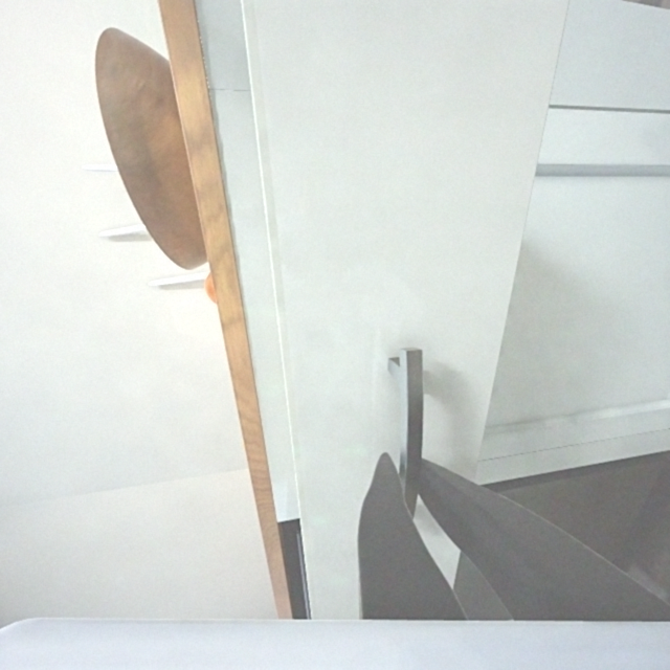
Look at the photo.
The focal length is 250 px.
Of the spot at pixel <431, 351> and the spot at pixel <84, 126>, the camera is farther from the spot at pixel <84, 126>.
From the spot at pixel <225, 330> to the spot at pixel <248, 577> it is 1.915 meters.
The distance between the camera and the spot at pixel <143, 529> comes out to 1.226 meters.
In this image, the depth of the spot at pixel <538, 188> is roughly 0.293 meters.
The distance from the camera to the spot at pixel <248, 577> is 1.465 meters.
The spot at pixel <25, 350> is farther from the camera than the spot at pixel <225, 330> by 0.608 meters.
